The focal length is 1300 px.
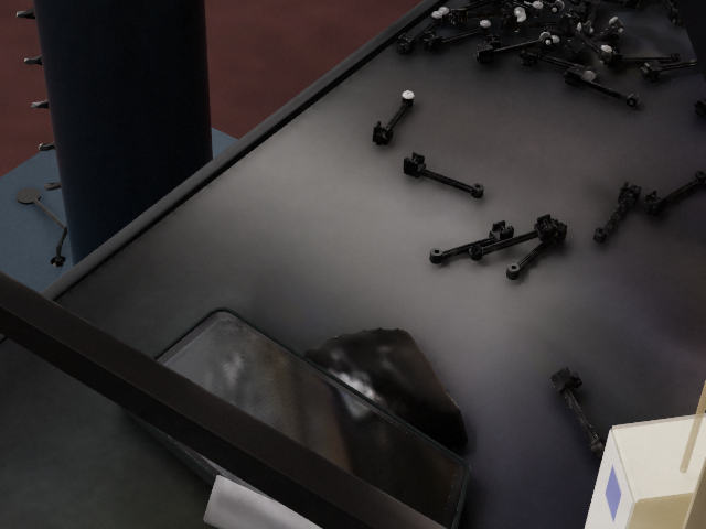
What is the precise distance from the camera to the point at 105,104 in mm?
1171

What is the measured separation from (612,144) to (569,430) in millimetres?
233

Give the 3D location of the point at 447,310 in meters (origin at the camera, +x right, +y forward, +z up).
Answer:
(0.048, 0.665, -0.023)

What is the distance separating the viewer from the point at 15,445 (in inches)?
23.19

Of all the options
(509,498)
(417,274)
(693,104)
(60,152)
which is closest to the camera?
(509,498)

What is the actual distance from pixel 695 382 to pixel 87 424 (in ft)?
0.95

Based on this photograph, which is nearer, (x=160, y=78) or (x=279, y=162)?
(x=279, y=162)

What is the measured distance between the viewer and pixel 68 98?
118.3cm

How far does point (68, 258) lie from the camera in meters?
1.43

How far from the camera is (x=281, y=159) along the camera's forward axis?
75.6 cm

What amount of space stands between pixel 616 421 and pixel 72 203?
0.79 m

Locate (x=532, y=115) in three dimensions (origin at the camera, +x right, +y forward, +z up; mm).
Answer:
(110, 798, 92)

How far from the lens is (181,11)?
1142 mm

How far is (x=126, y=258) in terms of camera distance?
2.254 ft

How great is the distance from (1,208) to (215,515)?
104.0 centimetres

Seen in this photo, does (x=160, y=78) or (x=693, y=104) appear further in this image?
(x=160, y=78)

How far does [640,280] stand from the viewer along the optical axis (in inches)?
27.04

